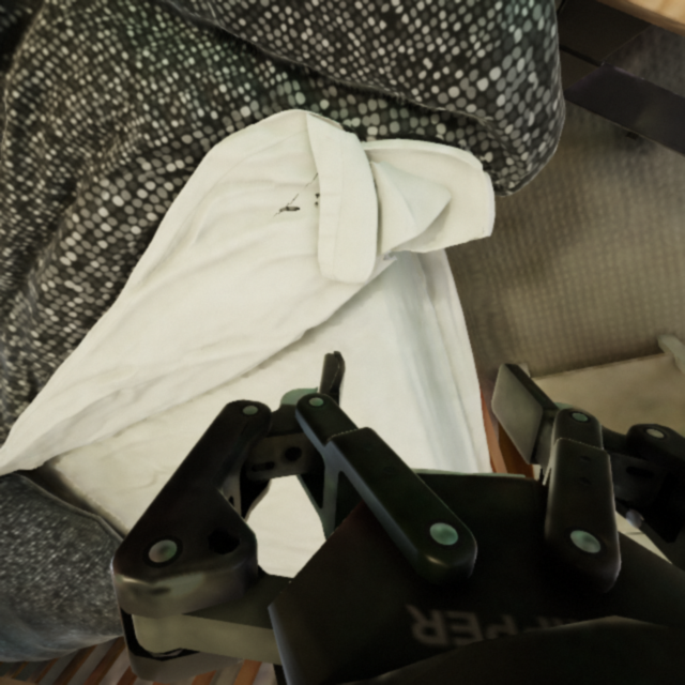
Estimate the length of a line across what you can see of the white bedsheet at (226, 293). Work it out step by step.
True size ≈ 17.7 cm
Edge pixels: (174, 200), (264, 360)
Size in pixels = √((264 − 174)² + (360 − 200)²) = 184 px
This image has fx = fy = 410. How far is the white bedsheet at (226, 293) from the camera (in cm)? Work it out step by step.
Distance = focal length × true size / size in pixels = 410 × 17.7 / 184 = 39.4 cm
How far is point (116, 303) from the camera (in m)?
0.43
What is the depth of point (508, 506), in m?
0.09
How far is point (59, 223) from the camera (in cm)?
39.2
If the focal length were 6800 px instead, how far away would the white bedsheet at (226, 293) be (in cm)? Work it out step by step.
Distance = focal length × true size / size in pixels = 6800 × 17.7 / 184 = 654.1 cm
